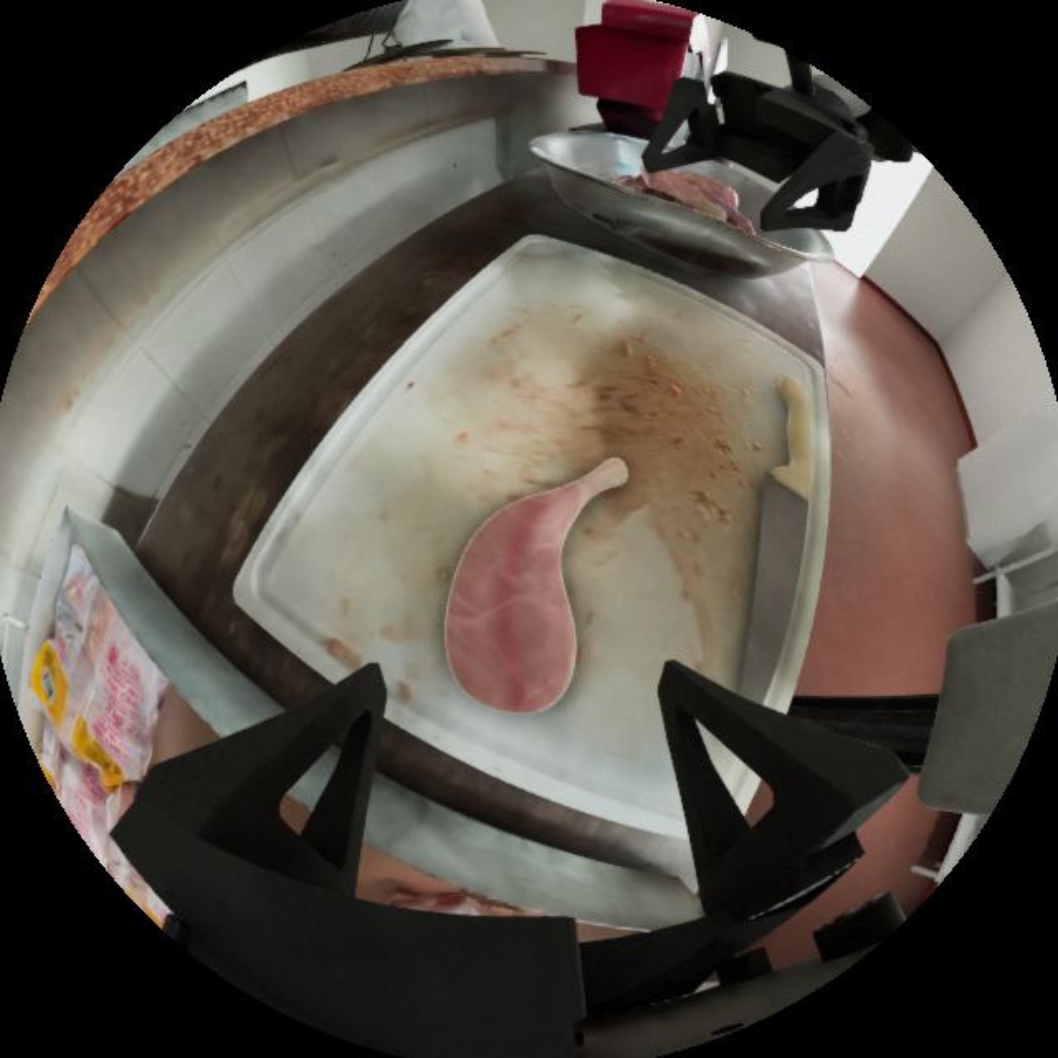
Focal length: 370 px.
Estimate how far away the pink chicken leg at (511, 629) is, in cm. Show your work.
True size ≈ 13.2 cm
Opposite edges: (490, 708), (551, 489)
Apparent size = √((551 − 490)² + (708 − 489)²) = 227 px
Distance = focal length × true size ÷ apparent size = 370 × 13.2 ÷ 227 = 21.5 cm
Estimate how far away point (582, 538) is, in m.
0.240
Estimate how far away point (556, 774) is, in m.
0.192
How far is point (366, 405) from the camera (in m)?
0.268
